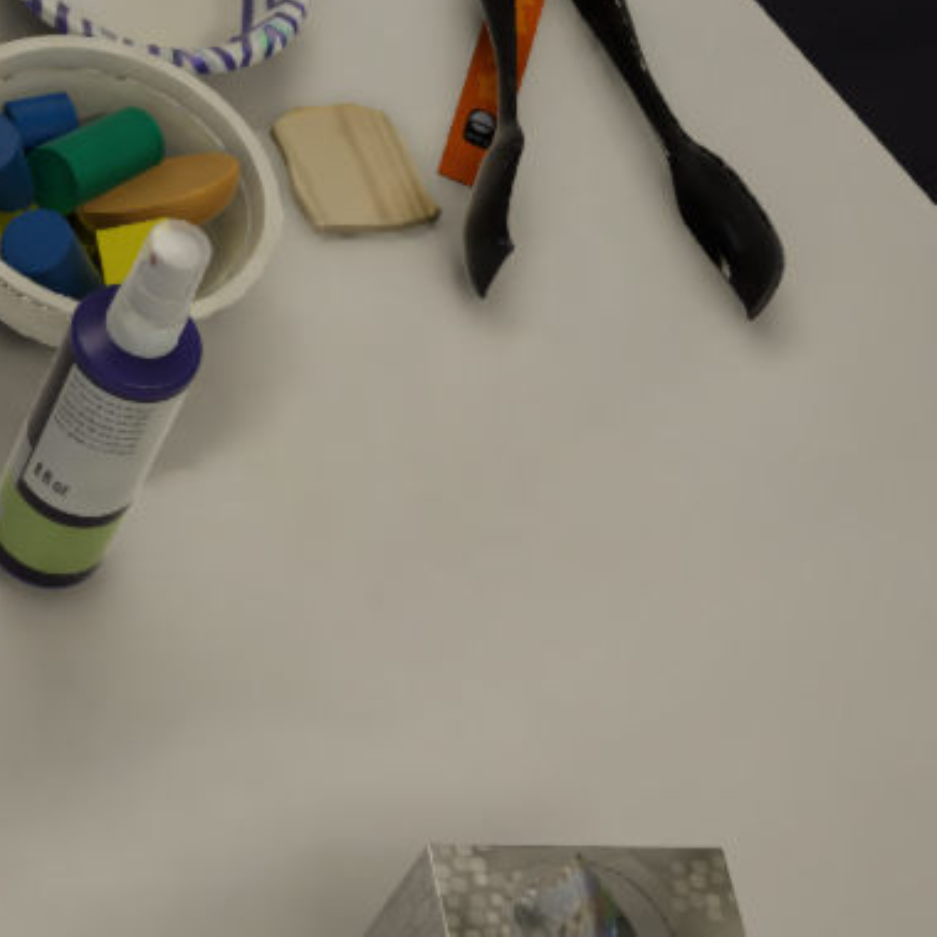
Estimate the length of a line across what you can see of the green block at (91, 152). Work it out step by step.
Real span ≈ 2.8 cm
Endpoints: (80, 128), (109, 190)
Span in the image = √((109 - 80)² + (190 - 128)²) = 68 px
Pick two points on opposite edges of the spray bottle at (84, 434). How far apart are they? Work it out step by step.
Real span ≈ 5.0 cm
Endpoints: (30, 411), (150, 464)
Span in the image = √((150 - 30)² + (464 - 411)²) = 131 px
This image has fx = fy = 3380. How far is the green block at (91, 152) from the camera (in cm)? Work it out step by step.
Depth = focal length × real span / span in the image = 3380 × 2.8 / 68 = 139.2 cm
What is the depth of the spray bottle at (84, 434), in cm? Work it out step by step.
Depth = focal length × real span / span in the image = 3380 × 5.0 / 131 = 129.0 cm
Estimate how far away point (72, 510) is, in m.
1.294
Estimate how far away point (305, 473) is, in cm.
141.4
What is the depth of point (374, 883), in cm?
130.4
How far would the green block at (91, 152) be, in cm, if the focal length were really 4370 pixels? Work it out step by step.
Depth = focal length × real span / span in the image = 4370 × 2.8 / 68 = 179.9 cm
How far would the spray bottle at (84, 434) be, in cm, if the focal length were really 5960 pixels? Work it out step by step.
Depth = focal length × real span / span in the image = 5960 × 5.0 / 131 = 227.5 cm
